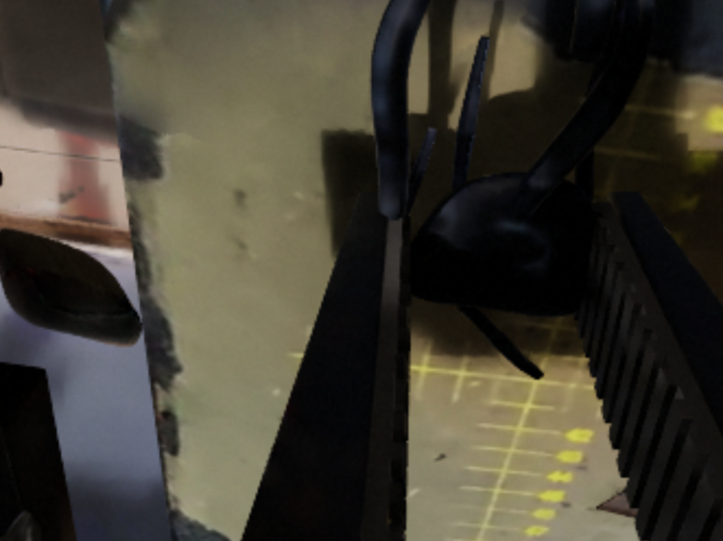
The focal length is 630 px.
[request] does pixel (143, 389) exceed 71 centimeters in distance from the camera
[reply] Yes.
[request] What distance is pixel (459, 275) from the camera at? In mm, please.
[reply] Roughly 95 millimeters.
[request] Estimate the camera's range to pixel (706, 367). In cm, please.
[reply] Roughly 6.2 centimeters.
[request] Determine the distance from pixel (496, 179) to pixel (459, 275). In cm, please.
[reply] Roughly 1.7 centimeters.
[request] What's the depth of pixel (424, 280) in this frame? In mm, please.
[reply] Roughly 96 millimeters.
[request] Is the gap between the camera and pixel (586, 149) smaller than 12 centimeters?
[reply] Yes.
